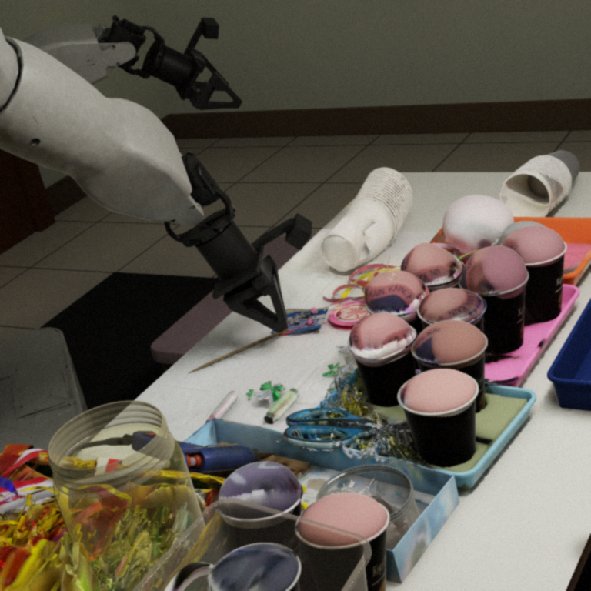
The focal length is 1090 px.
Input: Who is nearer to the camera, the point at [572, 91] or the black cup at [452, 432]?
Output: The black cup at [452, 432]
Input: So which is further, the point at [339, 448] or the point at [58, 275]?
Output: The point at [58, 275]
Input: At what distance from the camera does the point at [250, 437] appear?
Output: 119.8 cm
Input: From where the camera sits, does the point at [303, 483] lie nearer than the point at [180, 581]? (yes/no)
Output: No
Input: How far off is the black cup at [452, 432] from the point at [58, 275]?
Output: 197.7 cm
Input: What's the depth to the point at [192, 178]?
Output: 127.4 cm
